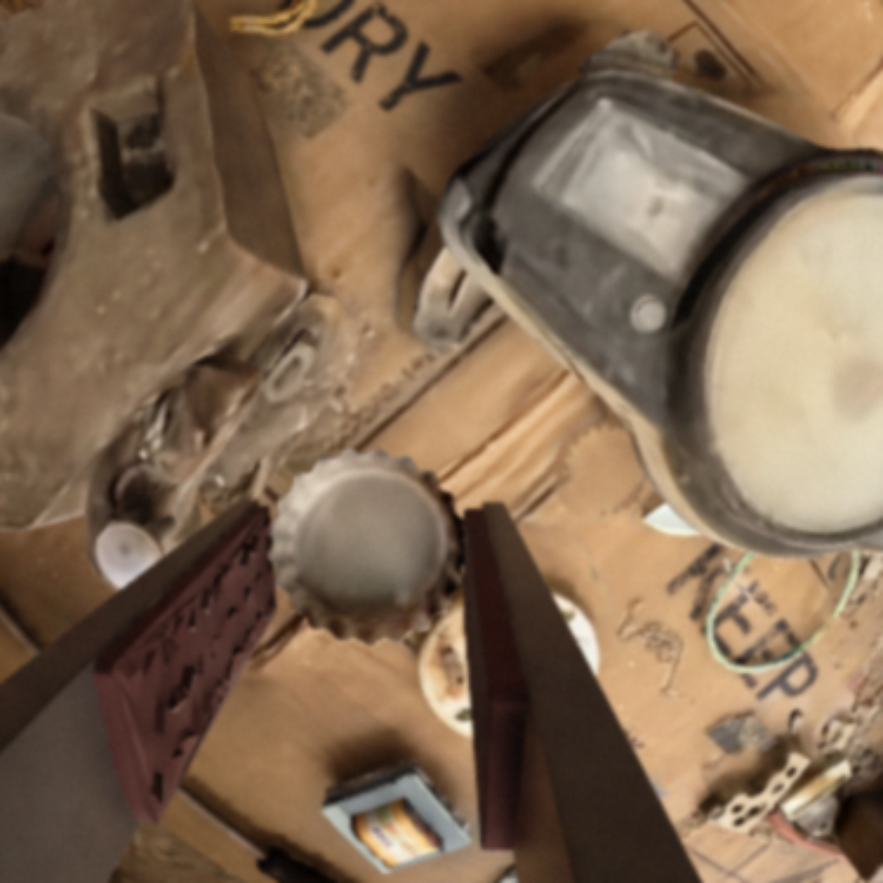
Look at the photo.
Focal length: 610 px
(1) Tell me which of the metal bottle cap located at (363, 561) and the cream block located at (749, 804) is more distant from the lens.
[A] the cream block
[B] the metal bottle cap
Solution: [A]
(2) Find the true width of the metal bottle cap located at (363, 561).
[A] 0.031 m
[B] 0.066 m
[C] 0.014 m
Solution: [A]
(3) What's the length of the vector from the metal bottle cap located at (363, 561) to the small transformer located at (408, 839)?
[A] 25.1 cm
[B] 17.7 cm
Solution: [B]
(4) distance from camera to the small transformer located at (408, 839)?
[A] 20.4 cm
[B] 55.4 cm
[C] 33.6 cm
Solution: [A]
